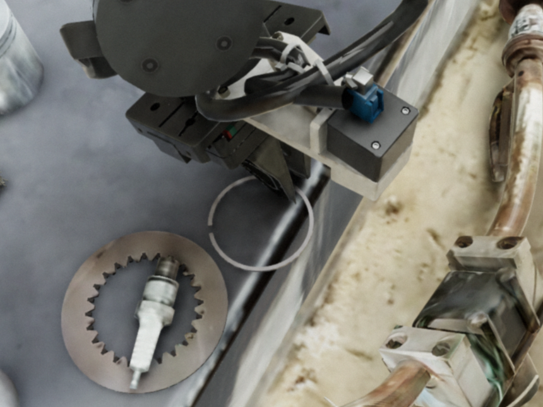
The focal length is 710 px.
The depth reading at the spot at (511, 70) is 60.2 centimeters.
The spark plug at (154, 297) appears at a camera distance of 40.0 centimeters.
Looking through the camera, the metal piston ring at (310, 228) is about 42.6 centimeters away.
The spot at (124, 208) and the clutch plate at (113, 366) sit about 9.9 centimeters from each other.
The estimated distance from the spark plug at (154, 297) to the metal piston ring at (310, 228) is 10.0 centimeters.
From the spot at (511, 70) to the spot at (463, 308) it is 24.0 centimeters.
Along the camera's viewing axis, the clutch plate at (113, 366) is 40.0 centimeters out.
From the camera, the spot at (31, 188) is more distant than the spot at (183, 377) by 6.1 centimeters.
